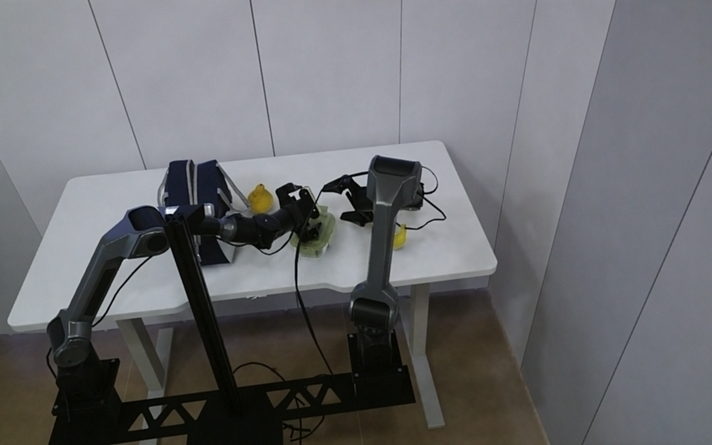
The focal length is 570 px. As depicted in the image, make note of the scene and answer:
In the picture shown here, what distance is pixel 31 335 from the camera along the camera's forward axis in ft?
7.501

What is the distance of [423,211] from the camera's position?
1596 mm

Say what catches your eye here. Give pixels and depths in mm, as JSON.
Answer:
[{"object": "yellow pear", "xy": [260, 193], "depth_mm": 1565}]

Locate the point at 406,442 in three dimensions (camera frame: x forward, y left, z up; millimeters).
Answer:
(1881, -168, -732)

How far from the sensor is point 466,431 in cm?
190.2

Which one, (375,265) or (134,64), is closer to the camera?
(375,265)

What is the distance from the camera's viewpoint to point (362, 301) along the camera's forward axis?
114.6 centimetres

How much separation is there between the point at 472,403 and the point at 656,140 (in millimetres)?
1194

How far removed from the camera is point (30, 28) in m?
1.499

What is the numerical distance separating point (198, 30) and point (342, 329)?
1241mm

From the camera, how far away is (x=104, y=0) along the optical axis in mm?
1475

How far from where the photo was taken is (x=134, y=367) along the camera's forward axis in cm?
214.7

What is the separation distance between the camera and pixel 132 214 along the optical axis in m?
1.109

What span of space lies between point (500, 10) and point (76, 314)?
4.389ft

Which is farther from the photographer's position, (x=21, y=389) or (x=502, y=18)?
(x=21, y=389)

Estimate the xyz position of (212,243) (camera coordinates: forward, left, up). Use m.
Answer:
(1.402, 0.357, -0.052)

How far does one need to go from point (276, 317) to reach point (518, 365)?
96.1cm

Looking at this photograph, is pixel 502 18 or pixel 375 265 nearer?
pixel 375 265
